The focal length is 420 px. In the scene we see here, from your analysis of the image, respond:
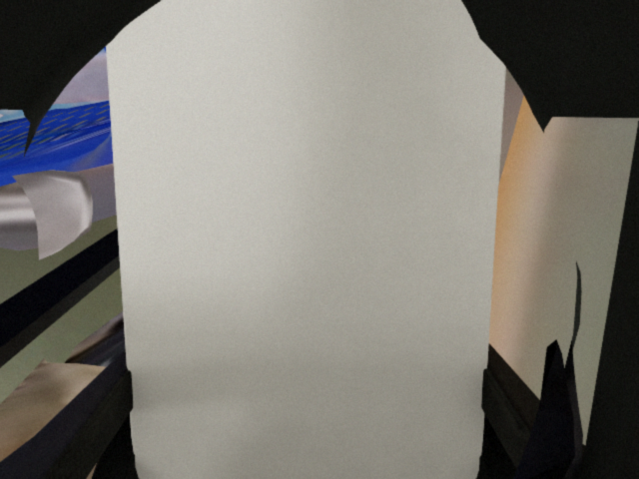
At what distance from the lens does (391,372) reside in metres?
0.098

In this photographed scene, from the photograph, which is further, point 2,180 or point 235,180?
point 2,180

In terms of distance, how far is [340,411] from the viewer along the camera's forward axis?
99 mm

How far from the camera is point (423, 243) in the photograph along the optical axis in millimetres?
94

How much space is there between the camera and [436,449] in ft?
0.330

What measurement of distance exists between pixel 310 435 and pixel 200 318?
3.8 cm

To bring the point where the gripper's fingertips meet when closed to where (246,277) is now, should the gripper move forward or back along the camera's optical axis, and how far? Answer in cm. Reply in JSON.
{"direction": "back", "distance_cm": 2.0}

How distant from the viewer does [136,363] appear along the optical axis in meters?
0.098

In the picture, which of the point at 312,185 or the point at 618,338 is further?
the point at 312,185

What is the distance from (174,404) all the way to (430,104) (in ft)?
0.292

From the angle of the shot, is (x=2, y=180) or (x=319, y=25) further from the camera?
(x=2, y=180)

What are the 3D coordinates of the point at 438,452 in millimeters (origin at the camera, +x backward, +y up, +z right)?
(-101, -51, 28)

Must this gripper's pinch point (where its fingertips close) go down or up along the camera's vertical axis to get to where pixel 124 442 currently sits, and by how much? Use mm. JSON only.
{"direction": "down", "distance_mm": 19}

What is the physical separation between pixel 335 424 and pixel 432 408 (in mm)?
23

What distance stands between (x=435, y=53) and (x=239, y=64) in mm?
41

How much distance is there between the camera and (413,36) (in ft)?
0.287

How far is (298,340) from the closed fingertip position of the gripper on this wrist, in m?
0.020

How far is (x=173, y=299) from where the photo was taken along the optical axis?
9.6cm

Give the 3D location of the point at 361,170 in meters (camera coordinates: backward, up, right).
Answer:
(-0.091, 0.015, 0.009)

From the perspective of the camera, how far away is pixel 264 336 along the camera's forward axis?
0.097 m

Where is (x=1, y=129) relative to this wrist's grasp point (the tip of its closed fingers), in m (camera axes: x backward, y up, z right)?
(-0.430, 0.172, -0.407)

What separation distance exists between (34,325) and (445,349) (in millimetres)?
551

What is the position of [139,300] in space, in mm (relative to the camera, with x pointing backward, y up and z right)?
(-96, -14, -41)

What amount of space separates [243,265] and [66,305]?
584mm

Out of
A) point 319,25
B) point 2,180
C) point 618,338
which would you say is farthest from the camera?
point 2,180

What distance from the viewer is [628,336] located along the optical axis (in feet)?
0.061

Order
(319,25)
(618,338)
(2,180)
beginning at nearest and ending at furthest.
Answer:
(618,338) < (319,25) < (2,180)
